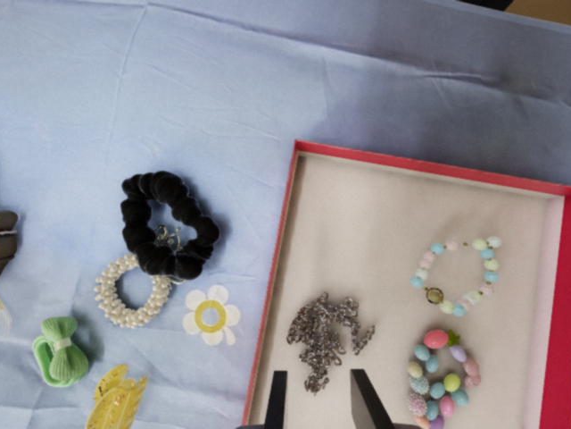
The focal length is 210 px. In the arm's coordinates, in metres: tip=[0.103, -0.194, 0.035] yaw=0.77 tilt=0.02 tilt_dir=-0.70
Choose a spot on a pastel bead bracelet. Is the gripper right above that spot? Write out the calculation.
Pastel bead bracelet: at (490, 275)
Going straight down, the gripper lands at: (309, 333)
Error right in the picture ≈ 0.136 m
Error up in the picture ≈ 0.048 m
Picture right, in the arm's axes = (cos(yaw), sin(yaw)) = (cos(0.77), sin(0.77)) = (0.718, 0.696)
Picture up, in the arm's axes = (-sin(yaw), cos(yaw)) = (-0.696, 0.718)
Move = error right · picture right + error up · picture up = 0.136 · (0.718, 0.696) + 0.048 · (-0.696, 0.718) = (0.064, 0.129) m
New position = tip + move = (0.103, -0.194) + (0.064, 0.129) = (0.167, -0.065) m
Distance to move = √(0.064² + 0.129²) = 0.144 m
Lined up (within 0.02 m)? 0.144 ≥ 0.02, so no
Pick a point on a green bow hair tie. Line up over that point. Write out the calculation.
Green bow hair tie: at (51, 357)
Going straight down, the gripper lands at: (309, 333)
Error right in the picture ≈ -0.205 m
Error up in the picture ≈ -0.019 m
Picture right, in the arm's axes = (cos(yaw), sin(yaw)) = (cos(0.77), sin(0.77)) = (0.718, 0.696)
Picture up, in the arm's axes = (-sin(yaw), cos(yaw)) = (-0.696, 0.718)
Move = error right · picture right + error up · picture up = -0.205 · (0.718, 0.696) + (-0.019) · (-0.696, 0.718) = (-0.134, -0.156) m
New position = tip + move = (0.103, -0.194) + (-0.134, -0.156) = (-0.031, -0.350) m
Distance to move = √((-0.134)² + (-0.156)²) = 0.206 m
Lined up already (within 0.02 m)? 0.206 ≥ 0.02, so no
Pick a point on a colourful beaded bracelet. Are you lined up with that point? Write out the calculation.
Colourful beaded bracelet: at (436, 339)
Going straight down, the gripper lands at: (309, 333)
Error right in the picture ≈ 0.092 m
Error up in the picture ≈ 0.003 m
Picture right, in the arm's axes = (cos(yaw), sin(yaw)) = (cos(0.77), sin(0.77)) = (0.718, 0.696)
Picture up, in the arm's axes = (-sin(yaw), cos(yaw)) = (-0.696, 0.718)
Move = error right · picture right + error up · picture up = 0.092 · (0.718, 0.696) + 0.003 · (-0.696, 0.718) = (0.064, 0.066) m
New position = tip + move = (0.103, -0.194) + (0.064, 0.066) = (0.167, -0.128) m
Distance to move = √(0.064² + 0.066²) = 0.092 m
Lined up (within 0.02 m)? 0.092 ≥ 0.02, so no
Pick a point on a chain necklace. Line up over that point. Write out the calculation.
Chain necklace: at (312, 388)
Going straight down, the gripper lands at: (309, 333)
Error right in the picture ≈ 0.001 m
Error up in the picture ≈ -0.030 m
Picture right, in the arm's axes = (cos(yaw), sin(yaw)) = (cos(0.77), sin(0.77)) = (0.718, 0.696)
Picture up, in the arm's axes = (-sin(yaw), cos(yaw)) = (-0.696, 0.718)
Move = error right · picture right + error up · picture up = 0.001 · (0.718, 0.696) + (-0.030) · (-0.696, 0.718) = (0.022, -0.021) m
New position = tip + move = (0.103, -0.194) + (0.022, -0.021) = (0.125, -0.215) m
Distance to move = √(0.022² + (-0.021)²) = 0.030 m
Lined up already (within 0.02 m)? 0.030 ≥ 0.02, so no
